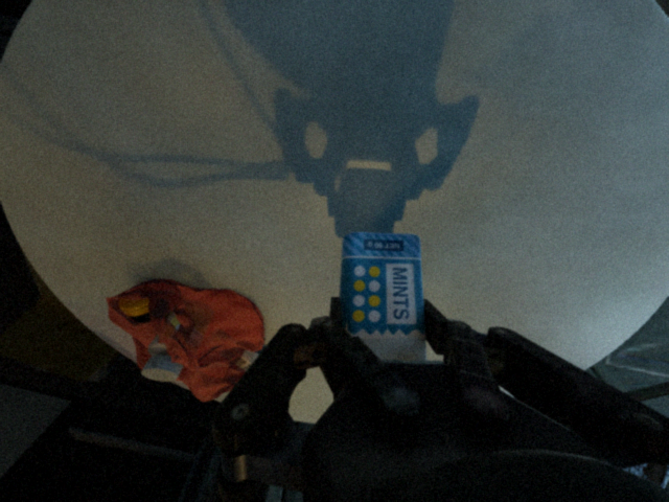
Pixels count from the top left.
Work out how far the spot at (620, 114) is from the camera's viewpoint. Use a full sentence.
The estimated depth of the spot at (620, 114) from the camera is 159 mm.
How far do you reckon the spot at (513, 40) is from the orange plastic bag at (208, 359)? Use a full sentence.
The spot at (513, 40) and the orange plastic bag at (208, 359) are 446 mm apart.
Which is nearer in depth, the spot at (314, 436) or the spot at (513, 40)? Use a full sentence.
Of the two, the spot at (314, 436) and the spot at (513, 40), the one nearest the camera is the spot at (314, 436).
